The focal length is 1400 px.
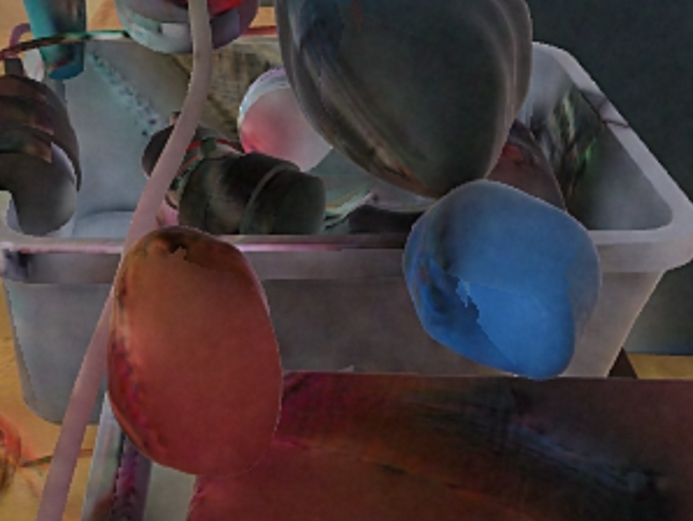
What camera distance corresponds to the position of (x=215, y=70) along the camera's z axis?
2.809 ft

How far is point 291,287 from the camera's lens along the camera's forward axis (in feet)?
2.05

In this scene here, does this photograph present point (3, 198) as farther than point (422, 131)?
Yes

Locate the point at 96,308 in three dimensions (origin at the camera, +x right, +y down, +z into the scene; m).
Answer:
(-0.109, 0.020, 0.623)

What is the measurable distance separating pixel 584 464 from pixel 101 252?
0.714 ft

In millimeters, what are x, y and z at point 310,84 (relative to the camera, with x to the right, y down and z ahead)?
(-16, -76, 605)

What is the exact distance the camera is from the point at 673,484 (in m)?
0.52

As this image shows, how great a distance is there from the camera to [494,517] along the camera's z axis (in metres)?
0.51

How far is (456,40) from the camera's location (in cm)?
56.8

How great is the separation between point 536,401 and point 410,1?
0.569 feet

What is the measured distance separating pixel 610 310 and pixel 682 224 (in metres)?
0.05

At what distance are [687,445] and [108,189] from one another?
45.0 cm

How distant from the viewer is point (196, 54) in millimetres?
647

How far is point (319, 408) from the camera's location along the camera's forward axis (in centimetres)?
57.4

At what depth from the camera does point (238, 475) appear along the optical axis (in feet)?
1.78
